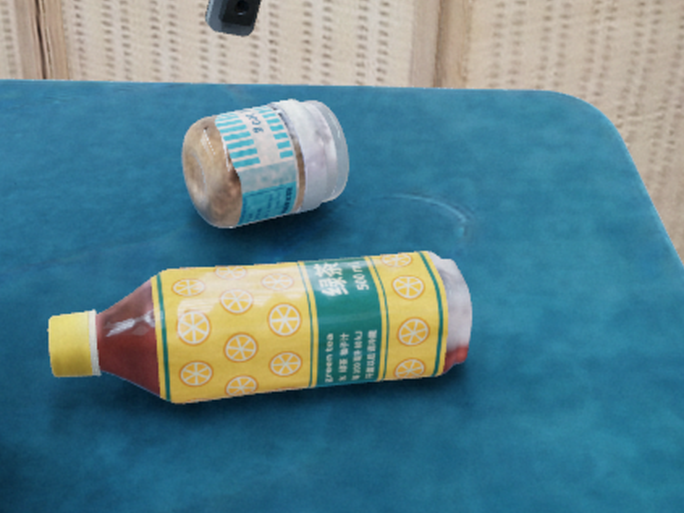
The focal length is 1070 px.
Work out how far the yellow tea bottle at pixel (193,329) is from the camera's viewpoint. It's roughly 0.497 m from the lens.
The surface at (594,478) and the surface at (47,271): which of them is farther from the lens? Farther: the surface at (47,271)
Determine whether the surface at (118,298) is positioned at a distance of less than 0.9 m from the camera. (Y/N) Y.
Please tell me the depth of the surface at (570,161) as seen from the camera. 0.772 m or so.
